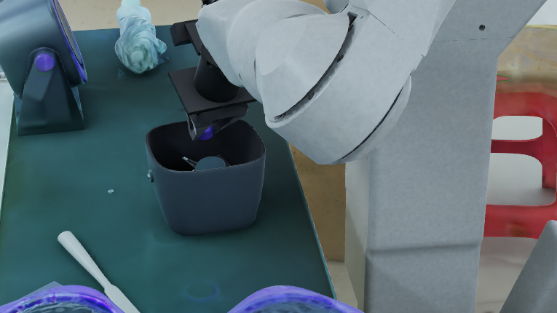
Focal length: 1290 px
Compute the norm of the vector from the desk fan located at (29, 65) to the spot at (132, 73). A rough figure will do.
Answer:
0.3 metres
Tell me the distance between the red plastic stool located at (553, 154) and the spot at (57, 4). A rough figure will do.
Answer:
1.7 metres
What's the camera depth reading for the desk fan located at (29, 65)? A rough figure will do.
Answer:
1.8 metres
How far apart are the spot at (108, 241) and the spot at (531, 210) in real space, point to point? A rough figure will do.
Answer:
1.5 metres
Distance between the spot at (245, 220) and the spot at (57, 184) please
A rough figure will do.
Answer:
0.3 metres
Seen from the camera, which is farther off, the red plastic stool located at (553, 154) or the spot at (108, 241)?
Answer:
the red plastic stool located at (553, 154)
